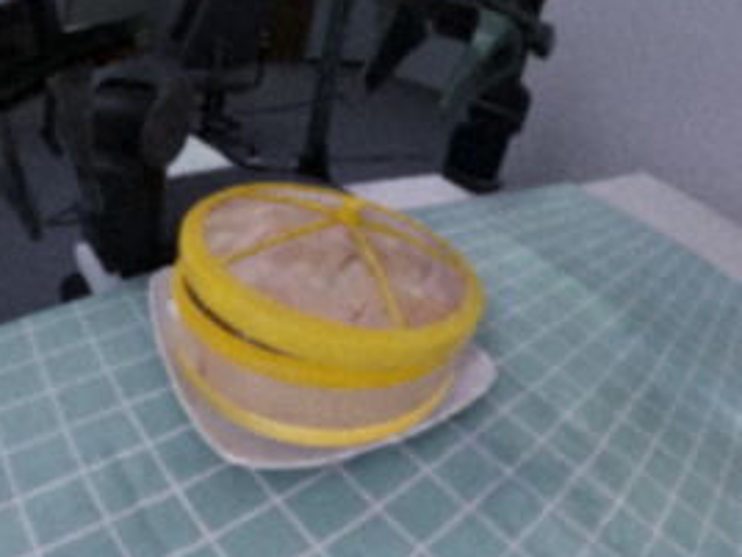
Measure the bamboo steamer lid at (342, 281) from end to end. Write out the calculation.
Physical size: about 20.1 cm
Edges: (180, 228), (476, 326)
Size in pixels = sqrt((476 - 180)^2 + (326 - 228)^2) = 312 px
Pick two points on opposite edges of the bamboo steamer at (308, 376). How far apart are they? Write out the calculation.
Physical size: about 17.7 cm
Edges: (175, 331), (423, 416)
Size in pixels = sqrt((423 - 175)^2 + (416 - 331)^2) = 262 px
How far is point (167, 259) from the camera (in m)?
0.445
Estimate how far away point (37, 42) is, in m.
0.157
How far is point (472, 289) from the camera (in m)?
0.343
